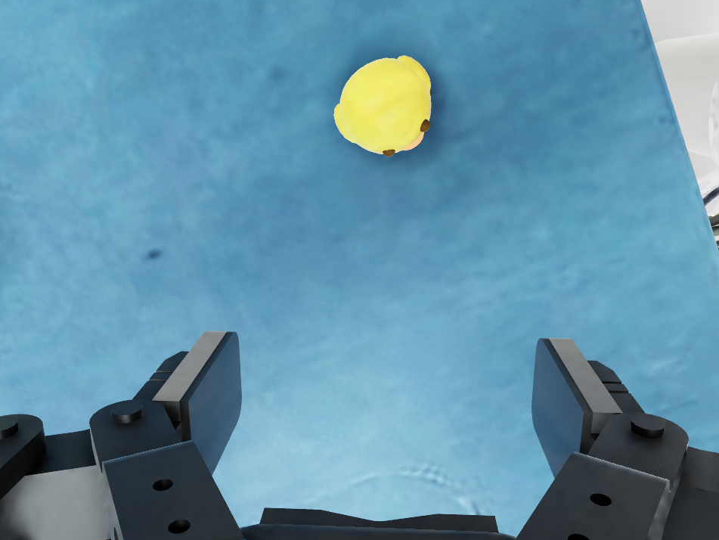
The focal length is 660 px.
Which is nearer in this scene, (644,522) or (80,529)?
(644,522)

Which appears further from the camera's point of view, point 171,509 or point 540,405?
point 540,405

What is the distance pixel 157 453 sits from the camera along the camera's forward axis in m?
0.090

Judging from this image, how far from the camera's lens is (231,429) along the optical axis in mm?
149

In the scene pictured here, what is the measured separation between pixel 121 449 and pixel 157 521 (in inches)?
1.07

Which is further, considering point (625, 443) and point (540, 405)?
point (540, 405)

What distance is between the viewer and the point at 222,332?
5.86 inches

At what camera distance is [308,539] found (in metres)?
0.082

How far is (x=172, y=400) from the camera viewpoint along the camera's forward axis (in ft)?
0.385

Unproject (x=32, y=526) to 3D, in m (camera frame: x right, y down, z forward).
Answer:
(-0.052, 0.041, 0.105)

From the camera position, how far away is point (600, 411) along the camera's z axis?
0.373 ft

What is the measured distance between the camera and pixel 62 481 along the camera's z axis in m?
0.104

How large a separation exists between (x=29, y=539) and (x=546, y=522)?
8.1cm

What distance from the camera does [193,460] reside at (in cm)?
8.8

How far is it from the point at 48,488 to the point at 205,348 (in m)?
0.043

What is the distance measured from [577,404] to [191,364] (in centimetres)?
7.4

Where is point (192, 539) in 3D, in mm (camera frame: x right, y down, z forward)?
(-18, 30, 73)
